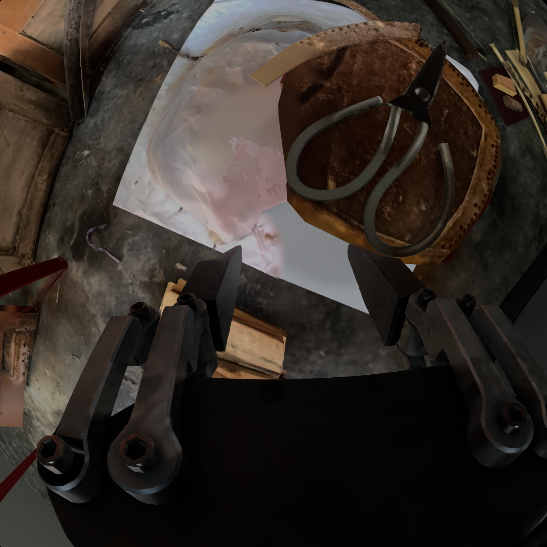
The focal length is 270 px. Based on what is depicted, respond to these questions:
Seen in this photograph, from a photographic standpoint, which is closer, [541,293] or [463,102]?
[463,102]

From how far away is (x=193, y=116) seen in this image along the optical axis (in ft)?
0.823

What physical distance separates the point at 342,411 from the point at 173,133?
325 mm

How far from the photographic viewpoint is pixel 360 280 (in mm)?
109

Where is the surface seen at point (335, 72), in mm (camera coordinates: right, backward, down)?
(45, -150, -145)

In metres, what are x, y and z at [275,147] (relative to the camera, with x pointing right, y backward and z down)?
(0.002, -0.254, -0.131)

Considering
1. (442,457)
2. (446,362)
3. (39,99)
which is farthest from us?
(39,99)

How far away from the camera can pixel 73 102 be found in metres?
0.324

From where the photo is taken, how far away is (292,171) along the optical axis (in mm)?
155

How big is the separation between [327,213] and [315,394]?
140 mm

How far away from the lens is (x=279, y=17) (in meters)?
0.286

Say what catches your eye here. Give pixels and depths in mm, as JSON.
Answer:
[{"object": "pale slat", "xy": [264, 352], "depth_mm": 349}, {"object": "dark red sheet", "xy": [509, 113], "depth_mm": 289}, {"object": "scissors", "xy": [418, 95], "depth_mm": 135}]

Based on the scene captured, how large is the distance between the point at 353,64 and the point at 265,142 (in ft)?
0.412

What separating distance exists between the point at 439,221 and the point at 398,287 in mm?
110

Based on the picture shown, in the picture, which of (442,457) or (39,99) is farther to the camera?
(39,99)

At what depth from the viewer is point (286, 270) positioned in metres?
0.380

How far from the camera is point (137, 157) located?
376 mm

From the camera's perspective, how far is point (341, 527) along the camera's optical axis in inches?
0.84
